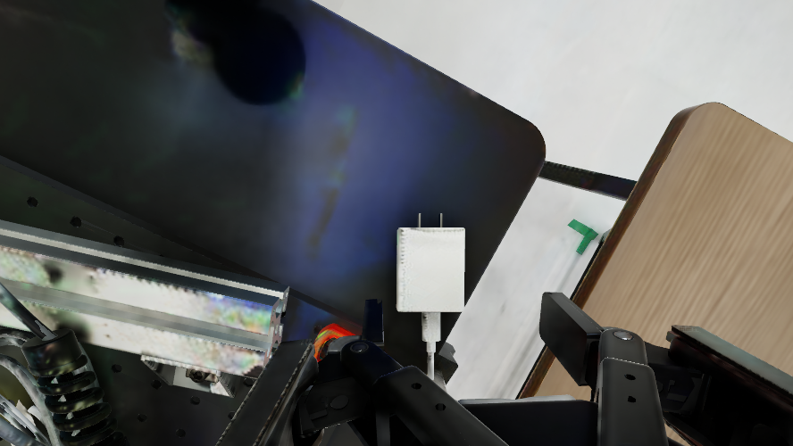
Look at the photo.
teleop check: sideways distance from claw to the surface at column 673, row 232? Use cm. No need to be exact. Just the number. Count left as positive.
-16

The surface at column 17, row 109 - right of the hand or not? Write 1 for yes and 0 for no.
0

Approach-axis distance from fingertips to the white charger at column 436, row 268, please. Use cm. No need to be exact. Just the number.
5

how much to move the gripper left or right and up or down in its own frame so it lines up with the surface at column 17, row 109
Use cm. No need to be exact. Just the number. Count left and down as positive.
24, -9

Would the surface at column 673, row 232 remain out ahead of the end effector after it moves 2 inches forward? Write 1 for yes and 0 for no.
1

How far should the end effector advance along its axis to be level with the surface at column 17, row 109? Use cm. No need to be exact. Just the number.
9

